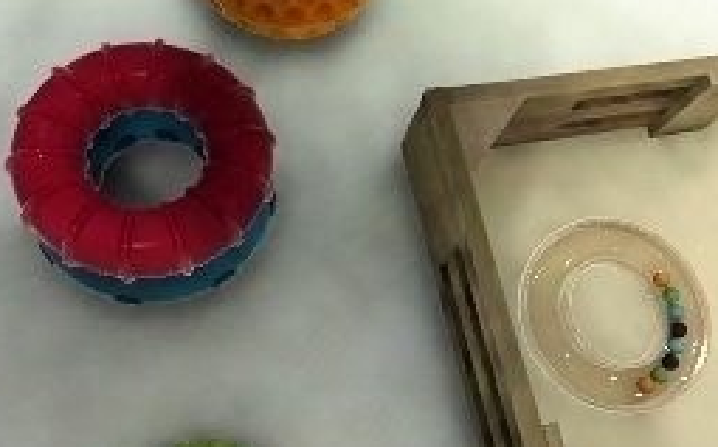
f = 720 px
Comparing how far point (494, 23) and the red toy @ (125, 85) are from the camera, the nearer is the red toy @ (125, 85).
As the crow flies, the red toy @ (125, 85) to the clear ring @ (682, 358) is 24.4 centimeters.
The clear ring @ (682, 358) appears at a camera distance of 29.1 centimeters.
Taking depth into account, point (94, 285) and point (235, 335) are 5.8 centimeters apart.
The distance from point (7, 125) to point (494, 23) is 23.5 centimeters.
The camera is separated from point (702, 201) by 34.4 centimeters.
